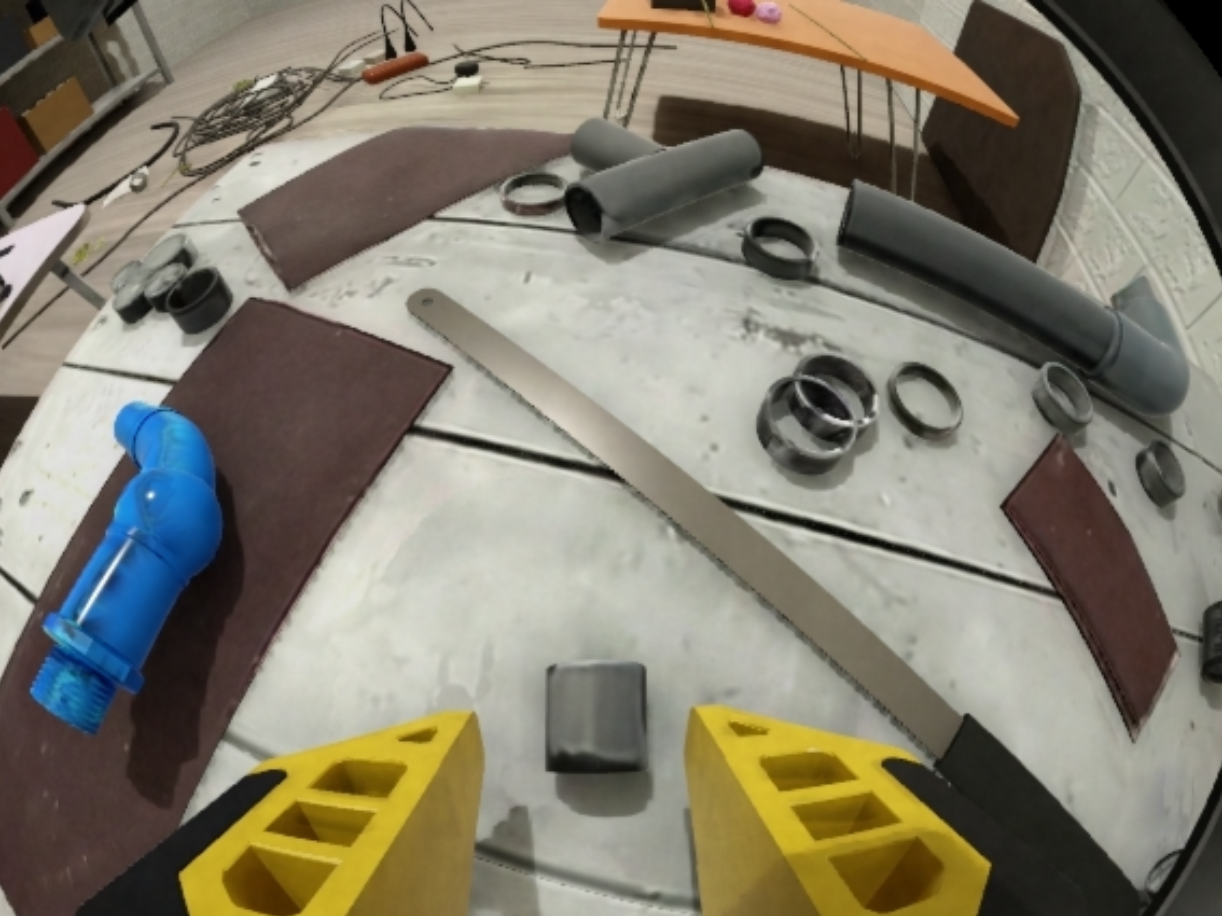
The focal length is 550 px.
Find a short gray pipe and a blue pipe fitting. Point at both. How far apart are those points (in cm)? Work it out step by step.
Short gray pipe: at (598, 733), depth ~ 10.0 cm
Blue pipe fitting: at (154, 546), depth ~ 11.3 cm
Gap across the image ~ 11.3 cm
Depth gap = 11.3 - 10.0 = 1.3 cm
Total distance = sqrt(gap across the image**2 + depth gap**2) = sqrt(11.3**2 + 1.3**2) = 11.4 cm
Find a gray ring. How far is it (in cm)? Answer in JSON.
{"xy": [807, 268], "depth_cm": 17.2}
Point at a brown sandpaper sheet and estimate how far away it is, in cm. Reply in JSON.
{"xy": [335, 195], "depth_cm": 22.1}
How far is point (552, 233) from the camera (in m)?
0.193
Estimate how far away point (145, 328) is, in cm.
19.7
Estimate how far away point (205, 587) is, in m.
0.139
